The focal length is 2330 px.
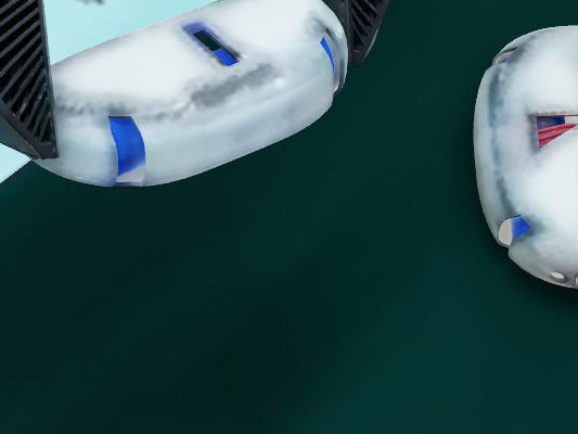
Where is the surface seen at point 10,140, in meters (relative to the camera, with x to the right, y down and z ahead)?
(-0.070, -0.019, 0.585)

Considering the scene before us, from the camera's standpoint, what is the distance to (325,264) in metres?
0.74

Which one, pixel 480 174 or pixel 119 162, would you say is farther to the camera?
pixel 480 174

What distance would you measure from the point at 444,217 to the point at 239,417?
4.15 inches

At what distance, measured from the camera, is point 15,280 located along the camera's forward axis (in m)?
0.72

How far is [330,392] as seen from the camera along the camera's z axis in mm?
721

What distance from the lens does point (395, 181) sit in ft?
2.52

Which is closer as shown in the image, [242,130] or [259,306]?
[242,130]

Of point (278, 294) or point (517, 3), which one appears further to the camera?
point (517, 3)

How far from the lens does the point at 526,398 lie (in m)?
0.73

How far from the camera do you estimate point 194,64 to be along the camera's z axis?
0.60 metres

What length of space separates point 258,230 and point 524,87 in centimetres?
10.2

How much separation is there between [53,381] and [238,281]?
70 millimetres

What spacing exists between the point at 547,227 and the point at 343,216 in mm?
66

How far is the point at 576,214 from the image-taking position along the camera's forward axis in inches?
29.21

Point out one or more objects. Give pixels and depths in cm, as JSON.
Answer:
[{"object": "white shell", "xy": [548, 211], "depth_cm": 74.3}, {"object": "cable", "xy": [563, 128], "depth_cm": 76.1}]

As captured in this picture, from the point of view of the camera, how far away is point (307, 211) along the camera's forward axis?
0.76m

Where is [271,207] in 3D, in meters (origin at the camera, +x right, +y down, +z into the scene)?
(-0.006, -0.003, 0.752)
